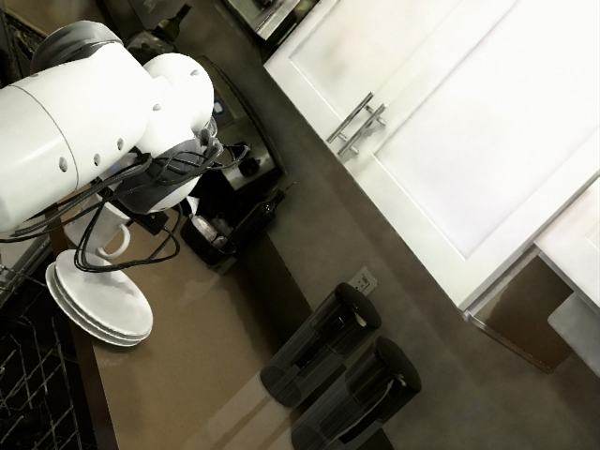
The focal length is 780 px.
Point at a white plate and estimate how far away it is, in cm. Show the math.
Position in the image: (118, 306)
Edges: (58, 255), (149, 330)
Size in pixels = sqrt((149 - 58)**2 + (330 - 255)**2) = 118 px
True size ~ 20.2 cm
Depth = focal length * true size / size in pixels = 780 * 20.2 / 118 = 133.5 cm
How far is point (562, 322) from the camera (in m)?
1.152
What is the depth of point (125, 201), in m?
0.816
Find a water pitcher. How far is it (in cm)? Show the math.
Position in the image: (324, 350)
Edges: (270, 393), (367, 297)
Size in pixels = sqrt((367 - 270)**2 + (393 - 297)**2) = 136 px
True size ~ 28.7 cm
Depth = focal length * true size / size in pixels = 780 * 28.7 / 136 = 164.6 cm
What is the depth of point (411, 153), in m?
1.432
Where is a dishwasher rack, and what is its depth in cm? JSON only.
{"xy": [42, 422], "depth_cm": 143.6}
